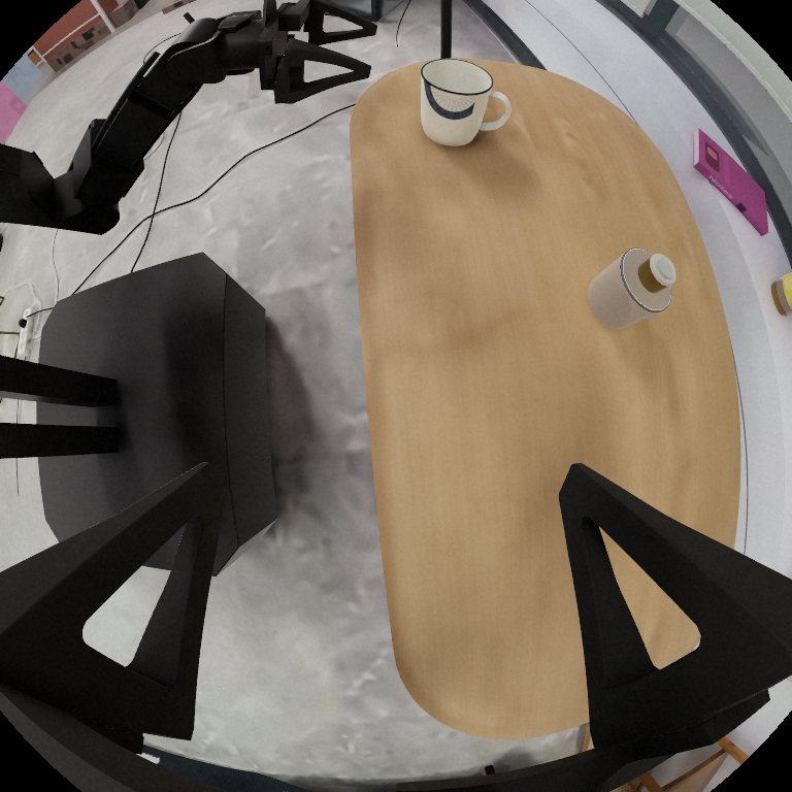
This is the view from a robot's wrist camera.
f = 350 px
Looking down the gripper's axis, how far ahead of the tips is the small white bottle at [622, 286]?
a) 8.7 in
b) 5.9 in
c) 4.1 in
a
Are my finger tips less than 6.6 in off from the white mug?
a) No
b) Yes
a
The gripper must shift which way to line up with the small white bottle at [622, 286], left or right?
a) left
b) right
b
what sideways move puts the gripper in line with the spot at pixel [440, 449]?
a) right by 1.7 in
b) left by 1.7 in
a
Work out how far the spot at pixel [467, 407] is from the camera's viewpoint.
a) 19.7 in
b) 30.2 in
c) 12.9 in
c
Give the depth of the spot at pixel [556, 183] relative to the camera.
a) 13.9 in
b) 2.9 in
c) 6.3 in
a
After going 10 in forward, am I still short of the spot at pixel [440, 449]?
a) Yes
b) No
b
